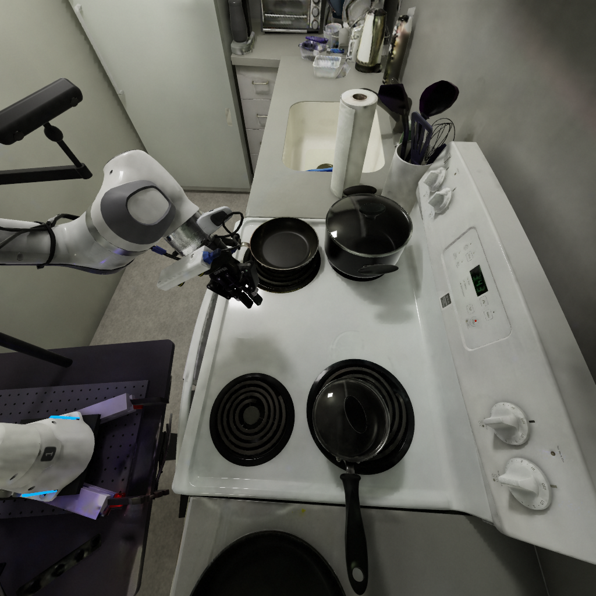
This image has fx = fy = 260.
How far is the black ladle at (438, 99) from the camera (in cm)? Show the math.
Physical size ≈ 7.4 cm
Opposite edges: (429, 86), (445, 110)
Size in the image = √((445 − 429)² + (110 − 86)²) = 29 px
Depth = focal length × physical size ÷ size in the image = 260 × 7.4 ÷ 29 = 66.3 cm
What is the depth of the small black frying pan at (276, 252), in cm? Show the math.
Physical size ≈ 19.9 cm
Opposite edges: (257, 261), (311, 226)
Size in the image = √((311 − 257)² + (261 − 226)²) = 64 px
Depth = focal length × physical size ÷ size in the image = 260 × 19.9 ÷ 64 = 80.8 cm
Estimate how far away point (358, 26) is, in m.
1.347
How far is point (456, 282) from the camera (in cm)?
53.9
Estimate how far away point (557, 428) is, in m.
0.331
